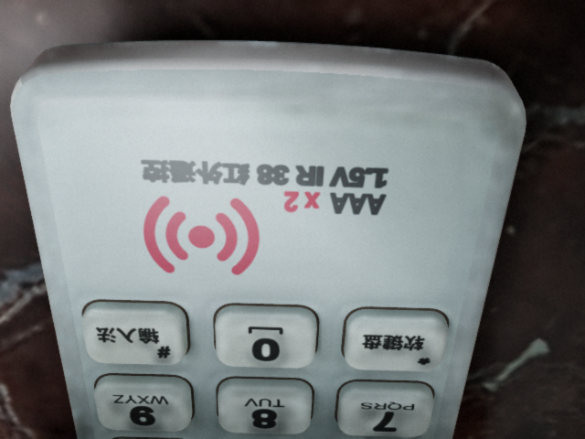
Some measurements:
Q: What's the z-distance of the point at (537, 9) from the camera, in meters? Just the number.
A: 0.068
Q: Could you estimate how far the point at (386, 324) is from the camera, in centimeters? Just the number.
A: 6.1
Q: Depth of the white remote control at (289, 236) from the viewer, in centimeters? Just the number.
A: 5.7
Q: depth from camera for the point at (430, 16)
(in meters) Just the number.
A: 0.069
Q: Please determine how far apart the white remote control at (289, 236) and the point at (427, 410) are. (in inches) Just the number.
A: 1.1
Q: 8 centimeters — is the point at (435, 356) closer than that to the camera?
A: Yes.
